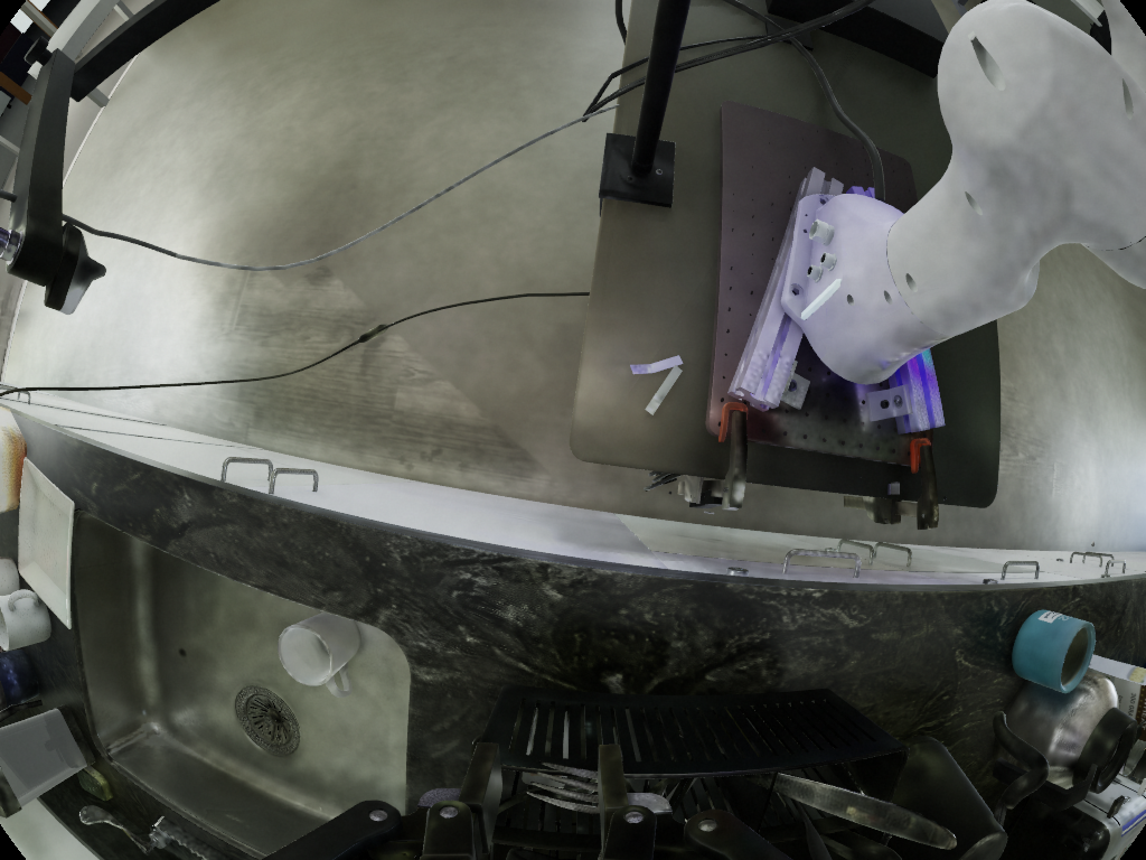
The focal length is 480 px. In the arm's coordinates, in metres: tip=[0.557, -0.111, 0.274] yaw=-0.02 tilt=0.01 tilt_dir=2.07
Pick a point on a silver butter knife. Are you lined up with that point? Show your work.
Silver butter knife: at (861, 811)
Where the gripper would land: (563, 602)
Error right in the image ≈ 0.151 m
Error up in the image ≈ -0.072 m
Image right, in the arm's axes = (cos(yaw), sin(yaw)) = (cos(-0.02), sin(-0.02)) = (1.000, -0.020)
Image up, in the arm's axes = (-sin(yaw), cos(yaw)) = (0.020, 1.000)
Move = error right × image right + error up × image up = 0.151 × (1.000, -0.020) + (-0.072) × (0.020, 1.000) = (0.150, -0.075) m
Target = tip + move = (0.557, -0.111) + (0.150, -0.075) = (0.707, -0.186) m
Length of the move = √(0.150² + (-0.075)²) = 0.168 m
Lined up (within 0.02 m)? 0.168 ≥ 0.02, so no
